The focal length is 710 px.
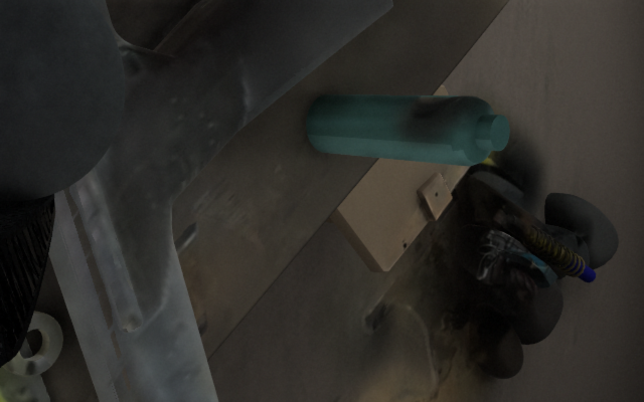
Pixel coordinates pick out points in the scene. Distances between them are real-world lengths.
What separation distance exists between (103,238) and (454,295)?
1576mm

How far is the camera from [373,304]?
1552 mm

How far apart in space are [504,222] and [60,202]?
62.23 inches

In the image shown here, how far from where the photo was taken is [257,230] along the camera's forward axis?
40.5 centimetres

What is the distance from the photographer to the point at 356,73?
0.455m

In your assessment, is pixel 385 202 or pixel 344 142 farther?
pixel 385 202

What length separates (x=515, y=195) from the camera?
1956 millimetres

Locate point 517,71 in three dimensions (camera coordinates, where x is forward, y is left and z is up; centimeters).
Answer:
(190.8, -52.6, 34.7)

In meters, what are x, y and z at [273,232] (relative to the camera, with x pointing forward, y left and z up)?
(0.414, 0.028, -0.018)

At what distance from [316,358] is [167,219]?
3.860 feet

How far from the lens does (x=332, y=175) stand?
1.465ft

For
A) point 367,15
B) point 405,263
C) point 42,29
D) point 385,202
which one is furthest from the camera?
point 405,263

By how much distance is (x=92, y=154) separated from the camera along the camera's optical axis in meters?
0.185

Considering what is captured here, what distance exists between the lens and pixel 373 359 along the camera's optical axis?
1.568 meters

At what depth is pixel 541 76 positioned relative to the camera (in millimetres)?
2006

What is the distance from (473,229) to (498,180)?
20.7cm

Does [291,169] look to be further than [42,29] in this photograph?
Yes
